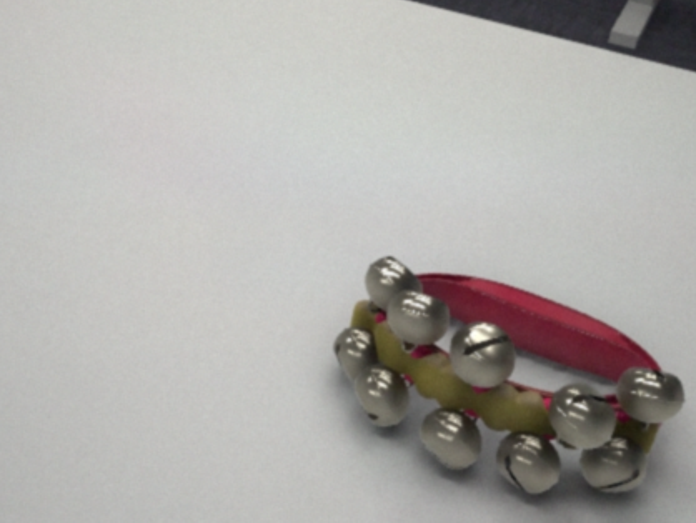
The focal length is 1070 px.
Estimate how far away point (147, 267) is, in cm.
39.1
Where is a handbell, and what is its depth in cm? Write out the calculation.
Location: (378, 365)
Endpoints: (350, 326), (653, 443)
Size in pixels = √((653 - 350)² + (443 - 326)²) = 325 px
Actual size ≈ 9.9 cm
Depth = focal length × actual size / size in pixels = 1070 × 9.9 / 325 = 32.6 cm
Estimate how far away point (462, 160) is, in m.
0.492
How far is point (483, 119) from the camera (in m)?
0.533
